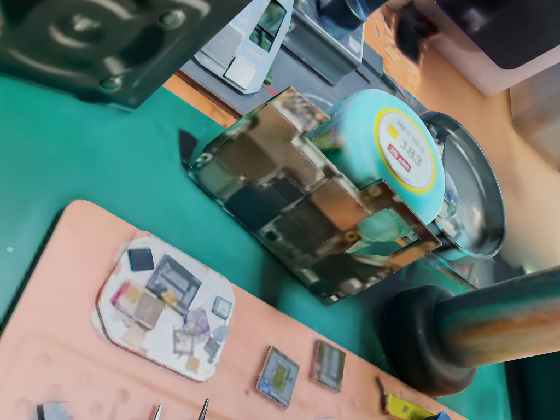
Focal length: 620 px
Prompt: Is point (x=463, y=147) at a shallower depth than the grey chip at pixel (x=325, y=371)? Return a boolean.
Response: False

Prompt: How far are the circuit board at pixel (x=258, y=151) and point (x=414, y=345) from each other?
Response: It's about 85 mm.

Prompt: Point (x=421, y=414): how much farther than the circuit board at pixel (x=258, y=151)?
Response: I'd say 32 mm.

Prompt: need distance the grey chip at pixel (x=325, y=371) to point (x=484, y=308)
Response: Estimated: 56 mm.

